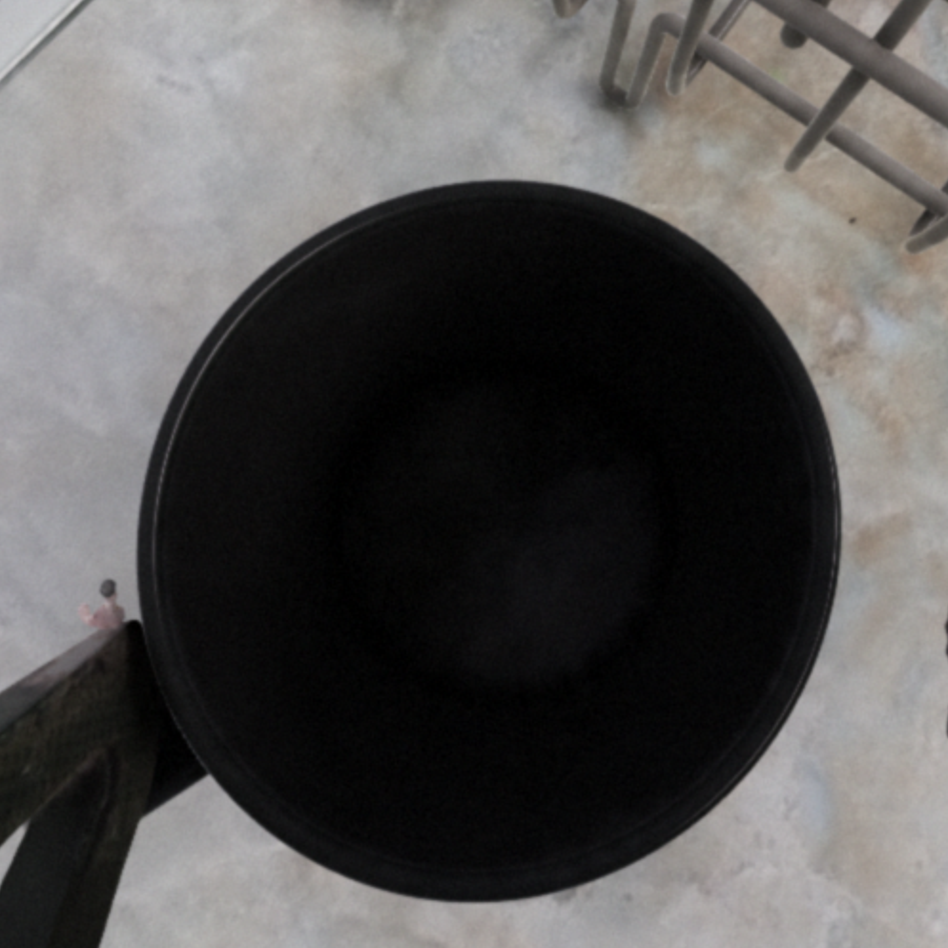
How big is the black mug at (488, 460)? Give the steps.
Real span ≈ 8.1 cm
Edges: (488, 179), (488, 902)
Apparent span = 902 − 179 = 723 px
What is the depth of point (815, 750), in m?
0.177
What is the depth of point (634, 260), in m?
0.107
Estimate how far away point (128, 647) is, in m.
0.091
